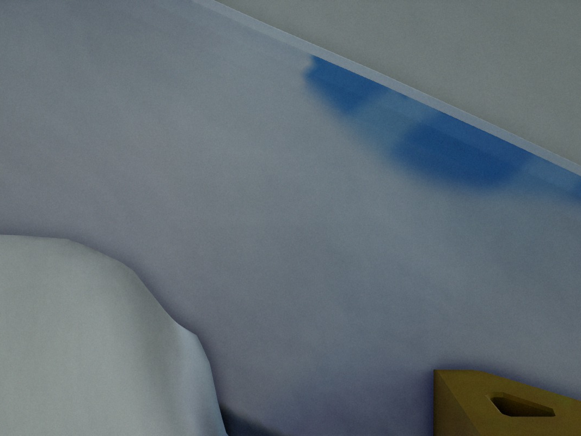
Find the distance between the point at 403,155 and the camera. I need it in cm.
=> I'd estimate 9.3 cm.
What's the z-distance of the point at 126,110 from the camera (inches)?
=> It's 3.6 in away.
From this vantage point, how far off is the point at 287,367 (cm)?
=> Depth: 9.3 cm.
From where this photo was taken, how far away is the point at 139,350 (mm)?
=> Close to 65 mm.
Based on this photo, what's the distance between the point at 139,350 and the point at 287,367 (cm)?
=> Somewhere around 3.1 cm.
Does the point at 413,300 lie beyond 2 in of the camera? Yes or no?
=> yes
